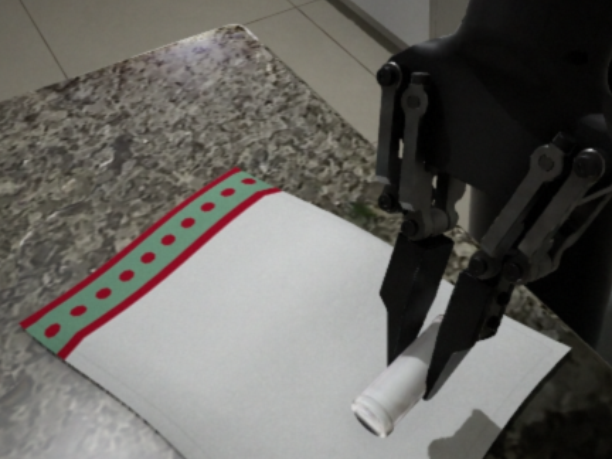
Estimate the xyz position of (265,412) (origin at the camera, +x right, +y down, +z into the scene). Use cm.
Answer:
(-1.7, 7.8, 34.5)

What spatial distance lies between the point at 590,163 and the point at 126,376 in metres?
0.232

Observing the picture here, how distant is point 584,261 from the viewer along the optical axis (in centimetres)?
62.6

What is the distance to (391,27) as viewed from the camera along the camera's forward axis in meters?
1.783

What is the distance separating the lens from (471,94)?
0.872ft

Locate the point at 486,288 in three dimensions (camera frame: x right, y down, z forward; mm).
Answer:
(62, 20, 275)

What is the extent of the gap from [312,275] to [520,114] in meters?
0.164

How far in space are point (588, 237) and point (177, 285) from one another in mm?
343

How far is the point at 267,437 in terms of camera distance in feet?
1.106

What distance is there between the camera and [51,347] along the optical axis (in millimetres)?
394

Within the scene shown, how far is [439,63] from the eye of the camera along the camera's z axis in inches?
10.71

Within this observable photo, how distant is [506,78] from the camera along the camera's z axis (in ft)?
0.837

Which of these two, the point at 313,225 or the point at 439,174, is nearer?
the point at 439,174

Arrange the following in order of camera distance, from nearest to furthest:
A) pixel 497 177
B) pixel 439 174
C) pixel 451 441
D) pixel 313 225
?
pixel 497 177 → pixel 439 174 → pixel 451 441 → pixel 313 225

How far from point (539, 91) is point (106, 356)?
234 millimetres

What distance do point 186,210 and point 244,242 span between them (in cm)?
4.6

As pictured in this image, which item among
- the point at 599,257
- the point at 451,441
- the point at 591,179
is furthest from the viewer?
the point at 599,257

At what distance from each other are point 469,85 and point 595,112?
0.143 feet

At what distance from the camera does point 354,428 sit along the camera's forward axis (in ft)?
1.109

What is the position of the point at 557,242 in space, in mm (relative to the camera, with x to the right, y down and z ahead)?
(85, 5, 272)

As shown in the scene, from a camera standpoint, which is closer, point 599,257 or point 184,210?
point 184,210

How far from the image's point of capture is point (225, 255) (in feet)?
1.386

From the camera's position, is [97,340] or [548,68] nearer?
[548,68]
